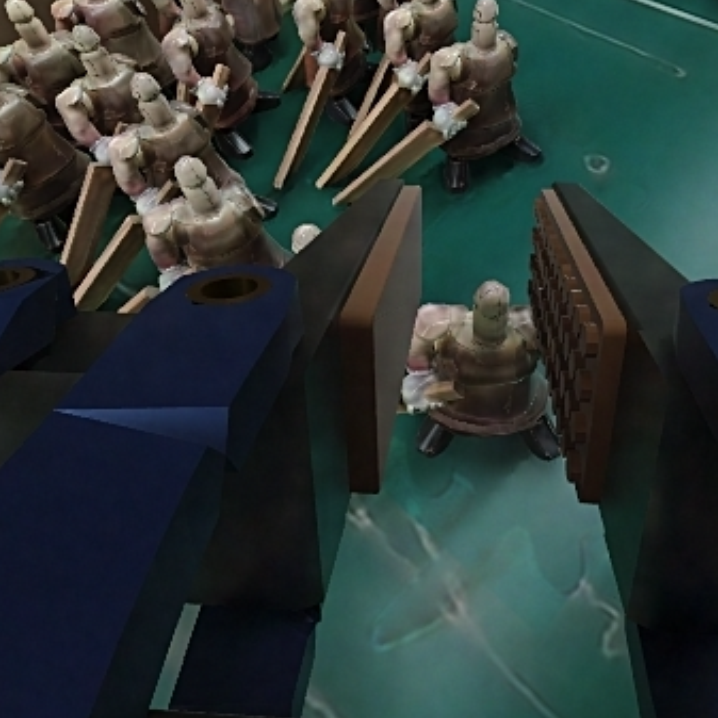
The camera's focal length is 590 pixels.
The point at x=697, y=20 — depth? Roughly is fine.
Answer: 23 cm.
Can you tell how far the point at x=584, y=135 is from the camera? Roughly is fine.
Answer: Looks like 20 cm.
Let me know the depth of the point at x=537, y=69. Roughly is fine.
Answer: The camera is 23 cm from the point at x=537, y=69.
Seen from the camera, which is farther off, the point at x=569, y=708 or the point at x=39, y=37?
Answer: The point at x=39, y=37 is farther.
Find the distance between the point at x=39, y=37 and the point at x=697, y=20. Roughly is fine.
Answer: Somewhere around 26 cm.
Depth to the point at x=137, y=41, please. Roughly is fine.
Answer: Approximately 22 cm.
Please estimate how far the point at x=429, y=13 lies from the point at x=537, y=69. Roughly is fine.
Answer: 7 cm
